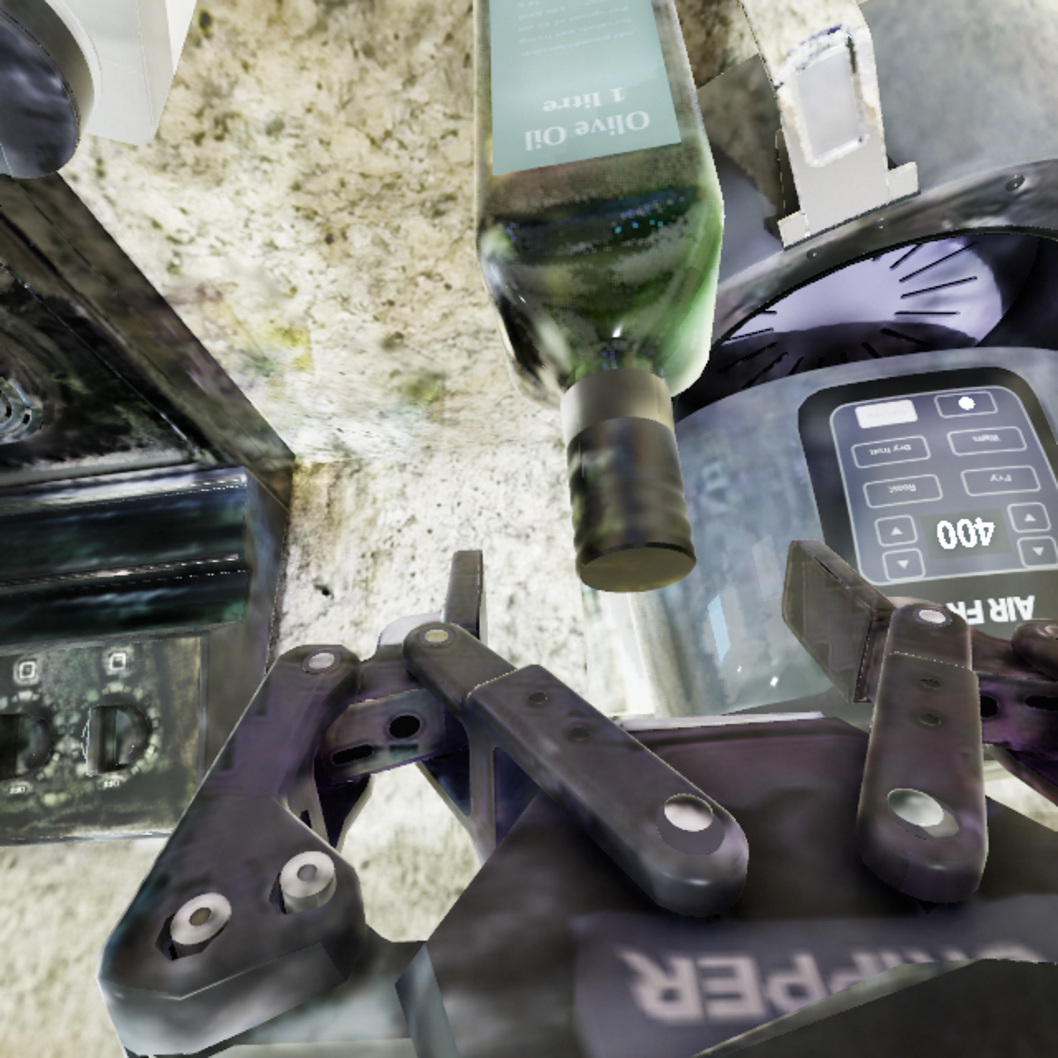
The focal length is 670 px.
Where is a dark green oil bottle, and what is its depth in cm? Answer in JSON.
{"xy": [595, 265], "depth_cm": 18.2}
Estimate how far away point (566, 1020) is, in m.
0.059
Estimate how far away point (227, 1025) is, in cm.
6.3
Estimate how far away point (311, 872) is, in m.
0.069
